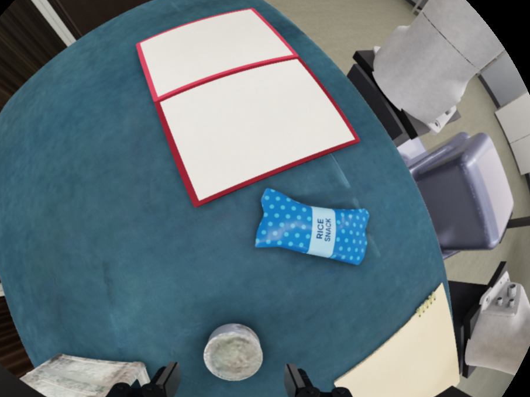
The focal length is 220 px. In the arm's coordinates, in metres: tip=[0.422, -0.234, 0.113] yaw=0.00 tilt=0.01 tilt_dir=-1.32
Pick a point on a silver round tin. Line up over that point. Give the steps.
Silver round tin: pixel (227, 328)
Spot straight below the gripper: (233, 352)
Error right in the image ≈ -0.006 m
Error up in the image ≈ 0.020 m
Image right, in the arm's axes = (cos(yaw), sin(yaw)) = (cos(0.00), sin(0.00)) = (1.000, 0.000)
Image up, in the arm's axes = (-sin(yaw), cos(yaw)) = (0.000, 1.000)
Move = error right * image right + error up * image up = -0.006 * (1.000, 0.000) + 0.020 * (0.000, 1.000) = (-0.006, 0.020) m
Target = tip + move = (0.422, -0.234) + (-0.006, 0.020) = (0.416, -0.214) m
Distance to move = sqrt((-0.006)^2 + 0.020^2) = 0.021 m
Lined up to begin with (within 0.02 m)? 0.021 >= 0.02, so no
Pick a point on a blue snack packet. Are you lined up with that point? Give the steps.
Blue snack packet: pixel (328, 238)
Spot straight below the gripper: (233, 352)
Error right in the image ≈ 0.096 m
Error up in the image ≈ 0.111 m
Image right, in the arm's axes = (cos(yaw), sin(yaw)) = (cos(0.00), sin(0.00)) = (1.000, 0.000)
Image up, in the arm's axes = (-sin(yaw), cos(yaw)) = (0.000, 1.000)
Move = error right * image right + error up * image up = 0.096 * (1.000, 0.000) + 0.111 * (0.000, 1.000) = (0.096, 0.111) m
Target = tip + move = (0.422, -0.234) + (0.096, 0.111) = (0.518, -0.123) m
Distance to move = sqrt(0.096^2 + 0.111^2) = 0.147 m
Lined up (within 0.02 m)? 0.147 >= 0.02, so no
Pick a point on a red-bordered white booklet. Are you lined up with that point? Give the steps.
Red-bordered white booklet: pixel (219, 120)
Spot straight below the gripper: (233, 352)
Error right in the image ≈ -0.017 m
Error up in the image ≈ 0.250 m
Image right, in the arm's axes = (cos(yaw), sin(yaw)) = (cos(0.00), sin(0.00)) = (1.000, 0.000)
Image up, in the arm's axes = (-sin(yaw), cos(yaw)) = (0.000, 1.000)
Move = error right * image right + error up * image up = -0.017 * (1.000, 0.000) + 0.250 * (0.000, 1.000) = (-0.017, 0.250) m
Target = tip + move = (0.422, -0.234) + (-0.017, 0.250) = (0.405, 0.016) m
Distance to move = sqrt((-0.017)^2 + 0.250^2) = 0.251 m
Lined up (within 0.02 m)? 0.251 >= 0.02, so no
